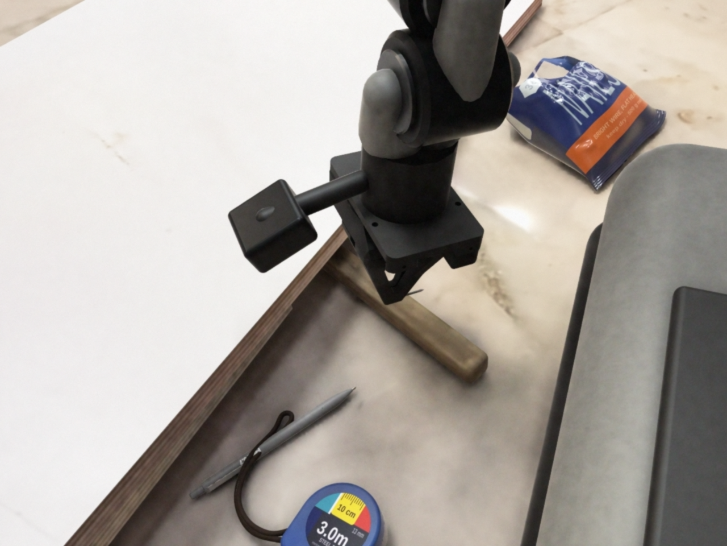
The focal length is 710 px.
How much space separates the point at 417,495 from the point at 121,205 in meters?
0.340

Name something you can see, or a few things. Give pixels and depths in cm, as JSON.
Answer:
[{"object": "grey pencil", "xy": [299, 427], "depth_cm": 54.1}, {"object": "blue tape measure", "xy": [333, 517], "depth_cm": 46.8}, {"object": "blue nail packet", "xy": [604, 129], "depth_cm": 68.2}]

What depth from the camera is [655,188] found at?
40.3cm

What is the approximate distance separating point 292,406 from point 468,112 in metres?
0.302

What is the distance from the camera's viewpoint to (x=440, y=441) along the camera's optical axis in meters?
0.531

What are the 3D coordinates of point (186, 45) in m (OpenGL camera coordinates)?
(-0.200, 0.256, -0.804)

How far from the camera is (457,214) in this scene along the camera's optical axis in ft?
1.450

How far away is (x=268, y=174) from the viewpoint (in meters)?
0.628

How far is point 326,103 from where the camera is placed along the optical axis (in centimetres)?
70.7

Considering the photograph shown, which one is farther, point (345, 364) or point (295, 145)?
point (295, 145)

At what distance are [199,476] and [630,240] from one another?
0.348 meters

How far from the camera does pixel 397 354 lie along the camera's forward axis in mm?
583

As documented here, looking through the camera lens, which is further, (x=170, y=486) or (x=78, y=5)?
(x=78, y=5)

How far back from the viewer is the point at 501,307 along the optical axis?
1.977 feet

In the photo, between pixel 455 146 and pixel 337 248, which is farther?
pixel 337 248

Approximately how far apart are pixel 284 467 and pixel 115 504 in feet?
0.450

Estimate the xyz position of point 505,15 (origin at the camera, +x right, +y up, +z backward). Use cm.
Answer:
(16.5, 29.9, -82.8)

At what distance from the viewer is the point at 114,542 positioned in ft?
1.660
